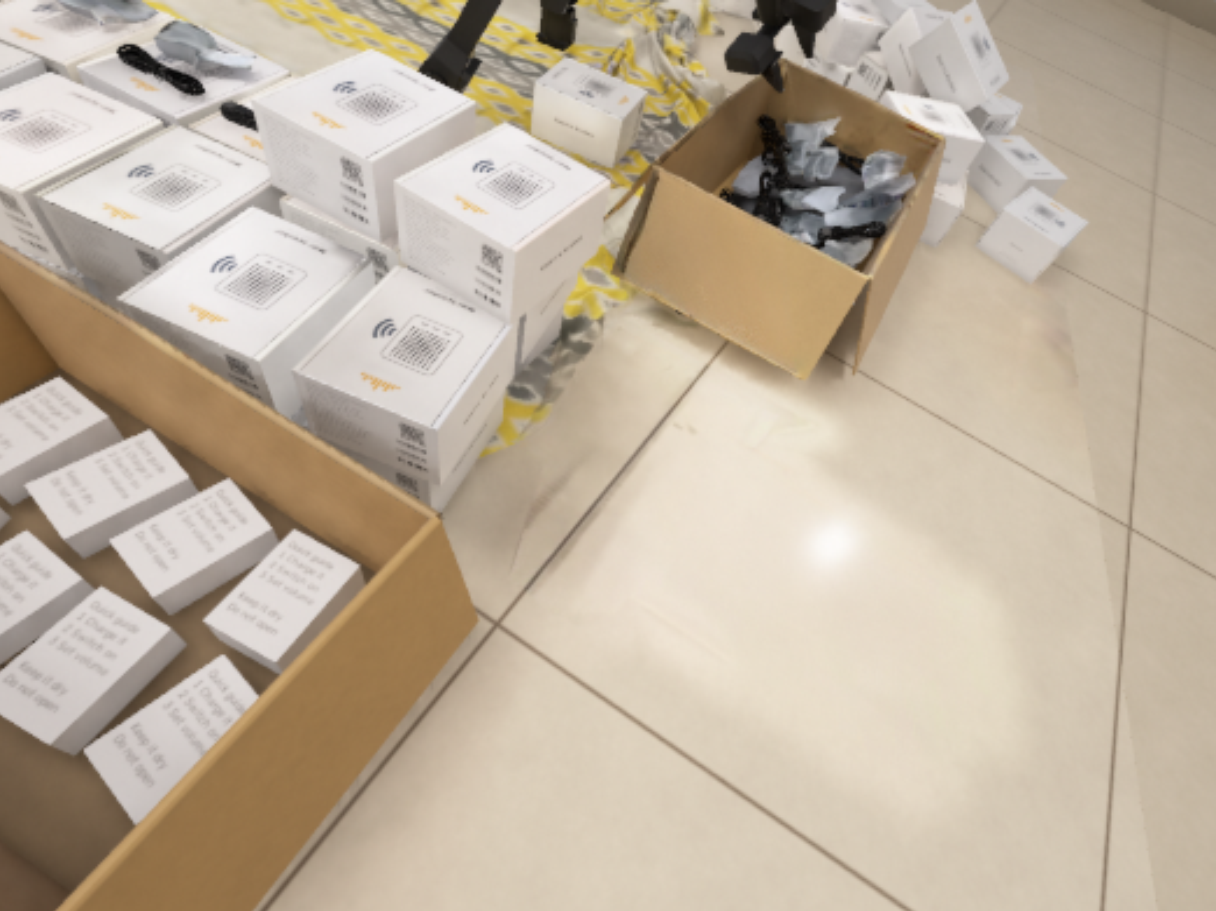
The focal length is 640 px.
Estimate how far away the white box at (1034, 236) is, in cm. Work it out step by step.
Real size ≈ 13.5 cm
Edges: (1001, 212), (1059, 255)
Apparent size = √((1059 − 1001)² + (255 − 212)²) = 72 px
Depth = focal length × real size / apparent size = 640 × 13.5 / 72 = 120.0 cm
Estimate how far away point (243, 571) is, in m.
0.59
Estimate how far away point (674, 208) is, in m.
0.82
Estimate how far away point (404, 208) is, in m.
0.57
